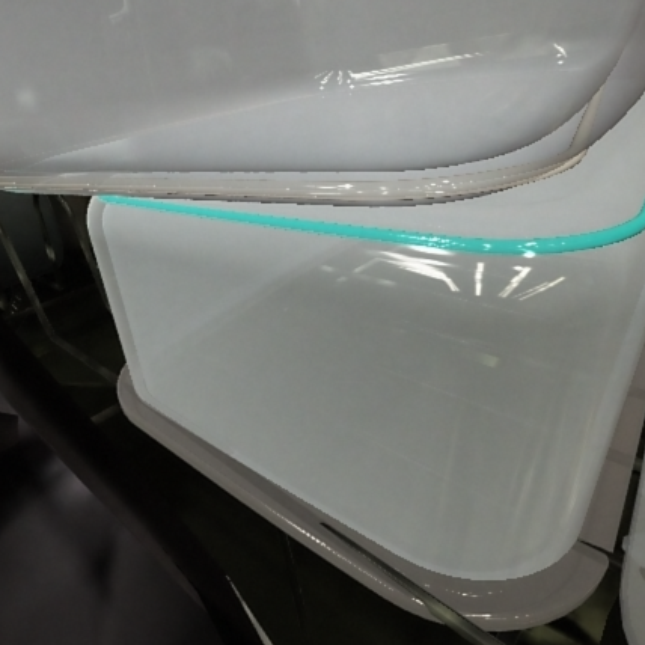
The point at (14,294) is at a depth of 8.5 inches.
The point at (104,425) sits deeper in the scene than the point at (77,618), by 4.3 inches.
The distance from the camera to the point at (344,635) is 3.6 inches.
